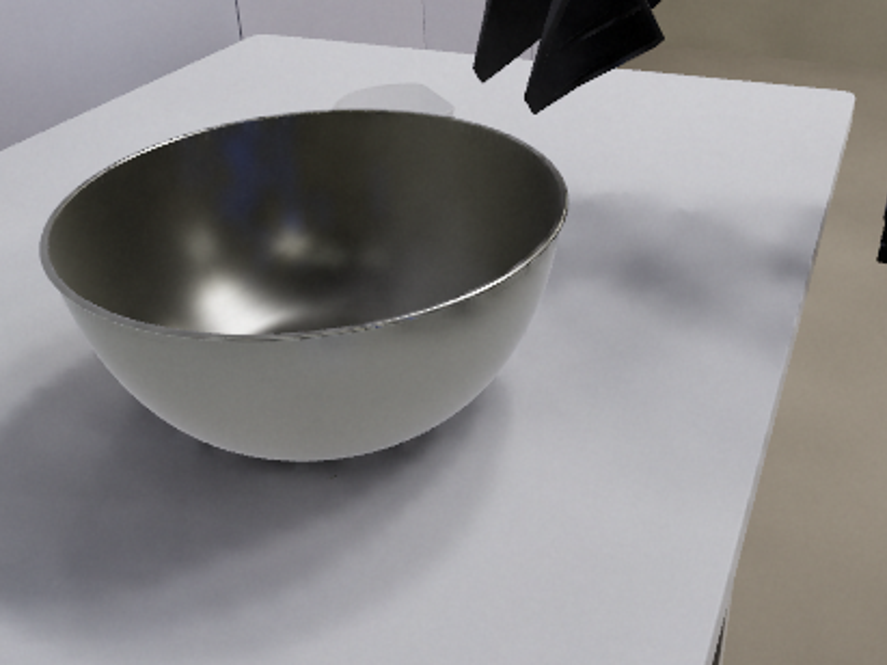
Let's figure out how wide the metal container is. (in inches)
around 6.9 in
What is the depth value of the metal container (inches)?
around 19.7 in
